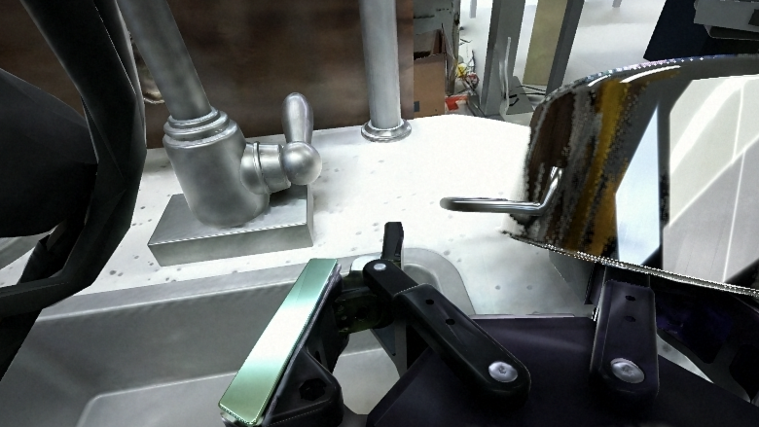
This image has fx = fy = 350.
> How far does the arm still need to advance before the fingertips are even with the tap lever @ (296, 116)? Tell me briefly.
Approximately 3.0 in.
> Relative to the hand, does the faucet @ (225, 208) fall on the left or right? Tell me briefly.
Confirmed: left.
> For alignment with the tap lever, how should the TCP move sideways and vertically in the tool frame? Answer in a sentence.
Translate 3.9 in to the left and 1.6 in up.
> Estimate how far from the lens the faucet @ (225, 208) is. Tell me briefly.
Approximately 7.6 in.
